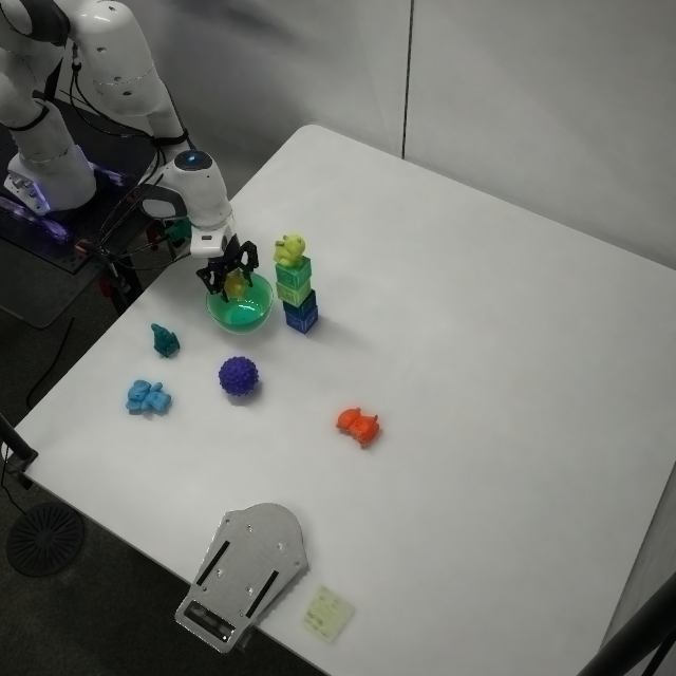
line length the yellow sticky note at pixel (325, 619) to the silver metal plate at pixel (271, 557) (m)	0.15
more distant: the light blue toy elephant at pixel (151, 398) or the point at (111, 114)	point at (111, 114)
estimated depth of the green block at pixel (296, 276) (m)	1.53
